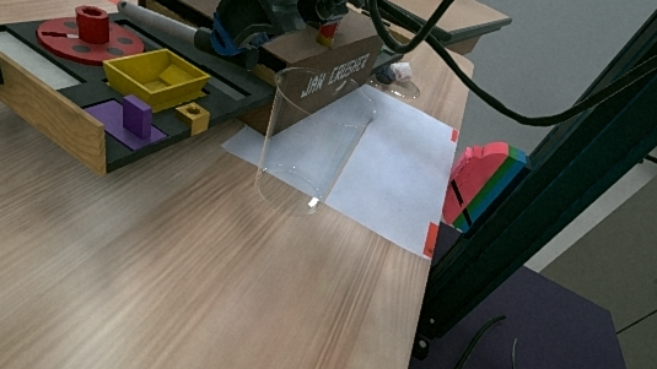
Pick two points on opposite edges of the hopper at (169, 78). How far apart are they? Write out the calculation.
True span ≈ 6.8 cm
Opposite edges: (115, 89), (204, 72)
Apparent span = √((204 - 115)² + (89 - 72)²) = 91 px
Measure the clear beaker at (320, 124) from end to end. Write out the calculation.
True span ≈ 11.3 cm
Opposite edges: (303, 216), (331, 73)
Apparent span = √((331 - 303)² + (216 - 73)²) = 146 px
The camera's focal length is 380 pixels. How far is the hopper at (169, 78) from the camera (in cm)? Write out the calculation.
Distance from the camera = focal length · true span / apparent span = 380 · 6.8 / 91 = 28.4 cm
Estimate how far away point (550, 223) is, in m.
0.407
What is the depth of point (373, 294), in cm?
27.9
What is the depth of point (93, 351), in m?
0.196
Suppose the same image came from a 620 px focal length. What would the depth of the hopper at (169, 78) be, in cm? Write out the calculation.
Distance from the camera = focal length · true span / apparent span = 620 · 6.8 / 91 = 46.3 cm
